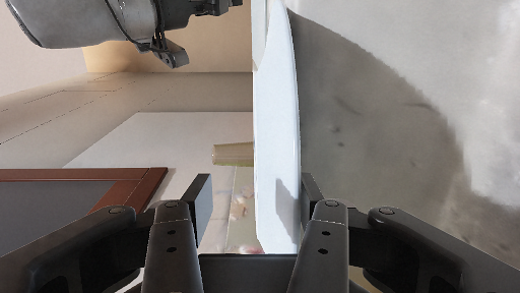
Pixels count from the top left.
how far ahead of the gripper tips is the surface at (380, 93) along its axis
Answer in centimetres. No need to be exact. 2 centimetres
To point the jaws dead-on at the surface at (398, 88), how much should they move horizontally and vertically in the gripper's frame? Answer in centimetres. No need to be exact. right by 8 centimetres and up by 6 centimetres
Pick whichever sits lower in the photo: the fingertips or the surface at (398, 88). the fingertips
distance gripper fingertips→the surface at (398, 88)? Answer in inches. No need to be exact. 4 inches
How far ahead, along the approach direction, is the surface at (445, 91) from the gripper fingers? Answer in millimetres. 6 millimetres
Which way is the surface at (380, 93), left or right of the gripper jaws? right
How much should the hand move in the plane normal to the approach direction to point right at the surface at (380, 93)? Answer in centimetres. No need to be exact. right by 7 centimetres and up by 5 centimetres
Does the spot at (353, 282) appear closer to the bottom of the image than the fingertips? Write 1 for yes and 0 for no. 1
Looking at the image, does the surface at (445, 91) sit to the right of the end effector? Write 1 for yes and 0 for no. 1
